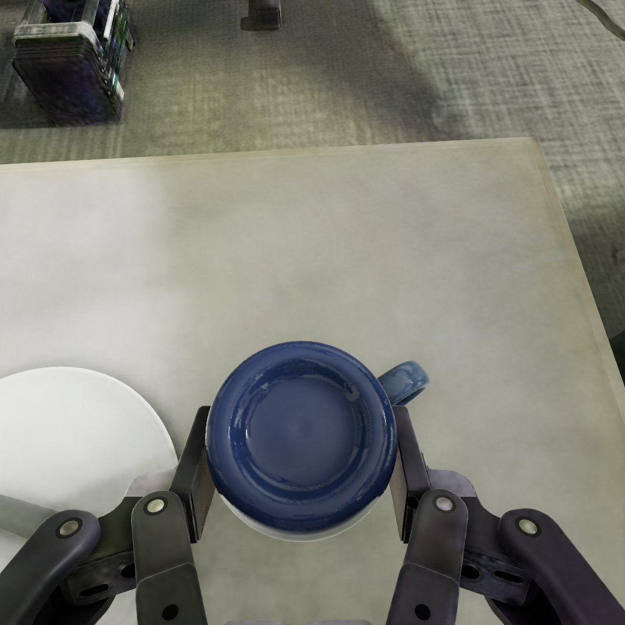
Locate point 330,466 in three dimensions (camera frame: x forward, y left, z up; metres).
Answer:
(0.123, -0.005, -0.043)

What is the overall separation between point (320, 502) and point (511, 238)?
21.4 centimetres

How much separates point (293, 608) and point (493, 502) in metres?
0.10

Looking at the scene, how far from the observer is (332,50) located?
997mm

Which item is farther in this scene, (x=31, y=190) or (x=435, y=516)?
(x=31, y=190)

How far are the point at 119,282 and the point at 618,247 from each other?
0.84 metres

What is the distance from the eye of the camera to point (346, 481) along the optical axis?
0.12 meters

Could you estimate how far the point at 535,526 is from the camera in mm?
103

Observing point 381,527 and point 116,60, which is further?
point 116,60

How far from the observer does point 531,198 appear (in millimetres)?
277

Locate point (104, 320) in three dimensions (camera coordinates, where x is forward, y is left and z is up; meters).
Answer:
(0.247, 0.118, -0.005)

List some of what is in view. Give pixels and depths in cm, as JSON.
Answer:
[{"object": "blue mug", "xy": [306, 403], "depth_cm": 13.1}]

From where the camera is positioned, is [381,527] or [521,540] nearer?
[521,540]

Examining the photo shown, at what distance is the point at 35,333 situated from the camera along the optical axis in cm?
24.5

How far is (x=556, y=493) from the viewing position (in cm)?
20.7

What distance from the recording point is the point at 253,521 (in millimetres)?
115

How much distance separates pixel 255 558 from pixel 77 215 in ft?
0.75

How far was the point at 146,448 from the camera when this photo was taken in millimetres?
208
